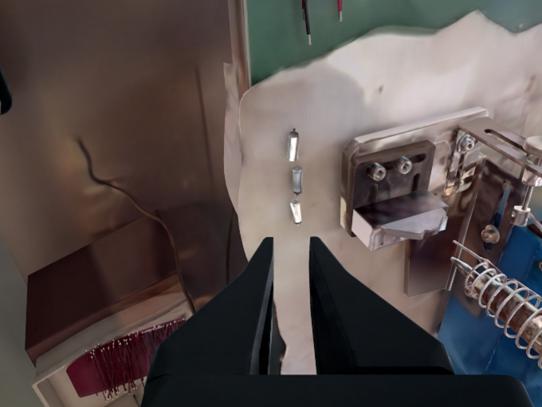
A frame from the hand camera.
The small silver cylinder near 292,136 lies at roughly twenty-two centimetres from the camera.
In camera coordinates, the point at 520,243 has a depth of twenty-seven centimetres.
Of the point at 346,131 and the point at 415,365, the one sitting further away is the point at 346,131.
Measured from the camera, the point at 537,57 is twenty-six centimetres away.
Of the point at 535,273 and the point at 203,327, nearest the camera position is the point at 203,327.
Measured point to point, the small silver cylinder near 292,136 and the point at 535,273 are seventeen centimetres apart.
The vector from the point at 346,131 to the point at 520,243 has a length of thirteen centimetres.
